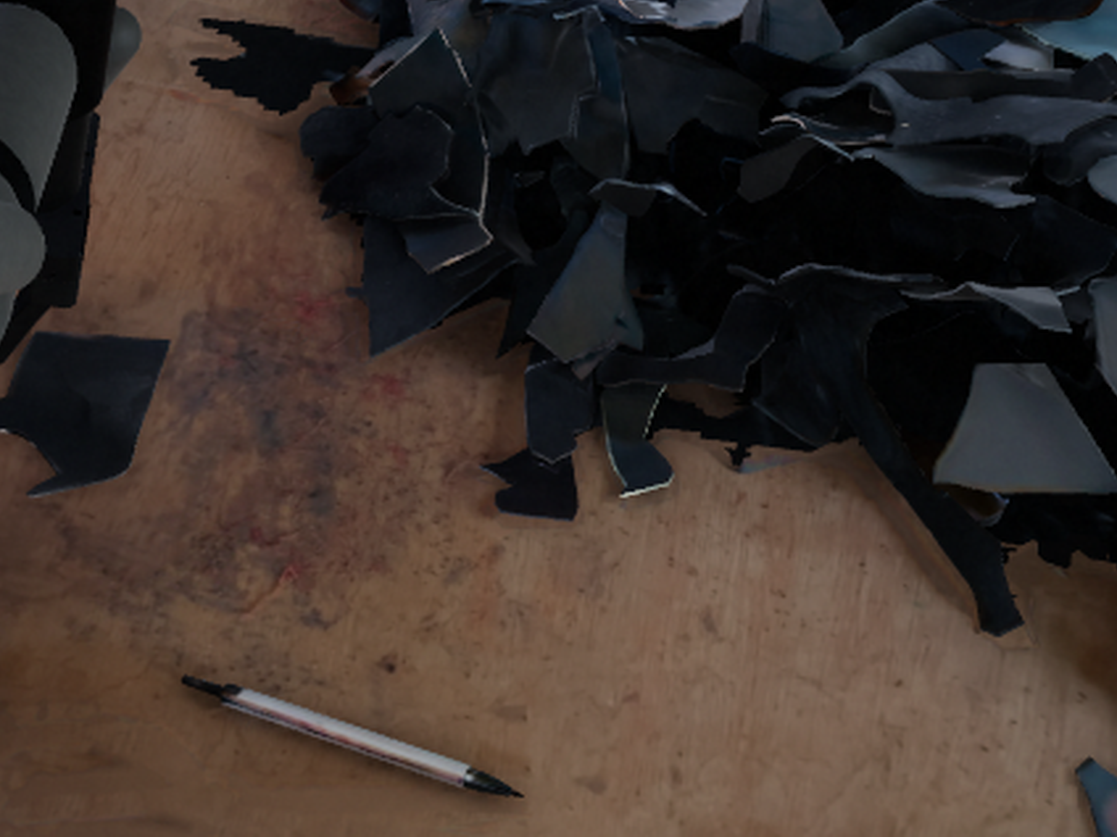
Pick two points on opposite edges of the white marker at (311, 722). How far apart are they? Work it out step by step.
Physical span ≈ 14.9 cm
Edge pixels: (182, 678), (523, 796)
Apparent span = √((523 - 182)² + (796 - 678)²) = 361 px
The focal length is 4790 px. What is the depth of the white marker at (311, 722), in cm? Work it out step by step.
Depth = focal length · physical span / apparent span = 4790 · 14.9 / 361 = 197.7 cm
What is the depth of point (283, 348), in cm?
210.7
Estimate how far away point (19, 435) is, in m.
2.05
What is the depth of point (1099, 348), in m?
1.97
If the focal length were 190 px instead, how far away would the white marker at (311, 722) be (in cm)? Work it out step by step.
Depth = focal length · physical span / apparent span = 190 · 14.9 / 361 = 7.8 cm
